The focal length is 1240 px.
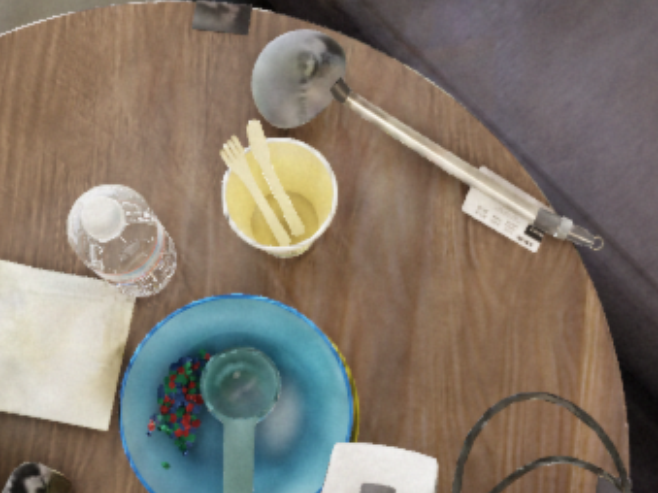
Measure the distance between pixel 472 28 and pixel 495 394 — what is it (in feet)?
2.781

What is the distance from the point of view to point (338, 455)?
2.439 ft

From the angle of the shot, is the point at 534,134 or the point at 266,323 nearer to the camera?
the point at 266,323

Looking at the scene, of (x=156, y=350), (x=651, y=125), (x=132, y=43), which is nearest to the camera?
(x=156, y=350)

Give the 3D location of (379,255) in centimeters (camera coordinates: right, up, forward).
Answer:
(4.2, -0.7, 104.6)

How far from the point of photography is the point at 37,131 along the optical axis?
41.92 inches

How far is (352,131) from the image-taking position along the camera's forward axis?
1065 millimetres

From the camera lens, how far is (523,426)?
1.021 metres

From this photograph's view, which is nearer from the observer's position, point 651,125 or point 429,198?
point 429,198

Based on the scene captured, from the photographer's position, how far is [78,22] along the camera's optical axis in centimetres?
108.3

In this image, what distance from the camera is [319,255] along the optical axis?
104.6 centimetres

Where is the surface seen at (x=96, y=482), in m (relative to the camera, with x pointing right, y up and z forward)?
(-0.192, -0.194, 1.012)

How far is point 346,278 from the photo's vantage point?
1043 mm

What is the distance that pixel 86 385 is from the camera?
1.015 m

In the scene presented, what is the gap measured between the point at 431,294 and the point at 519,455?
14.8 cm

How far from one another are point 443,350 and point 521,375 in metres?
0.066

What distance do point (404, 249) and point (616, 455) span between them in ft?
1.074
